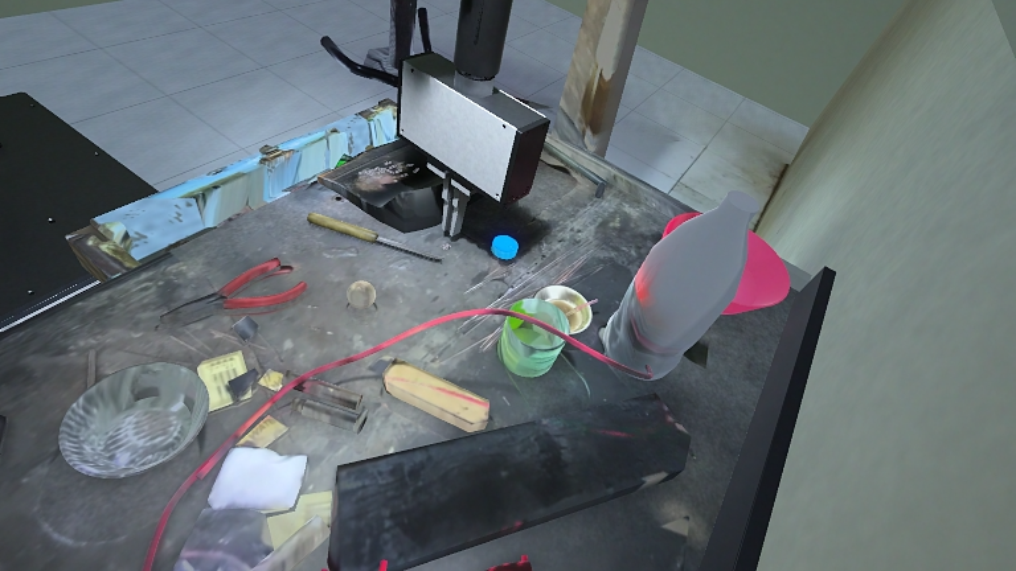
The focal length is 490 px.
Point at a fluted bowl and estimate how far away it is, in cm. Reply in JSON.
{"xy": [168, 402], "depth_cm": 39.0}
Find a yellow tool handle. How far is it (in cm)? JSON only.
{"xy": [326, 222], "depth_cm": 54.8}
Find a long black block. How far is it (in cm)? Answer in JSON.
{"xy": [373, 525], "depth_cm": 34.6}
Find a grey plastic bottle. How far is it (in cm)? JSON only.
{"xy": [659, 313], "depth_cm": 43.4}
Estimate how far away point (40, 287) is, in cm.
73.8
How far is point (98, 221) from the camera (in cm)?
53.2
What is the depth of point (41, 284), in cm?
74.1
